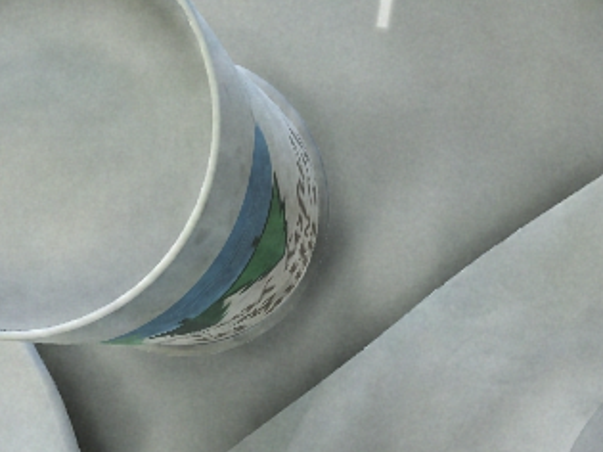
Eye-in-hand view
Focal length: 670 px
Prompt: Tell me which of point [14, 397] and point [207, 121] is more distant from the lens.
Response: point [14, 397]

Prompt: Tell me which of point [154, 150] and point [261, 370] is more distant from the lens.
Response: point [261, 370]

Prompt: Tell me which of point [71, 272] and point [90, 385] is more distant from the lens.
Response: point [90, 385]

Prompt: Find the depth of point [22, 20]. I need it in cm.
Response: approx. 10.4 cm

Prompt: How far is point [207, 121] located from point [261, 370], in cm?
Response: approx. 13.8 cm

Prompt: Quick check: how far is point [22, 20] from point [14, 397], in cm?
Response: approx. 14.9 cm

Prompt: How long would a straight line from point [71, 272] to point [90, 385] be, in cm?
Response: approx. 13.9 cm

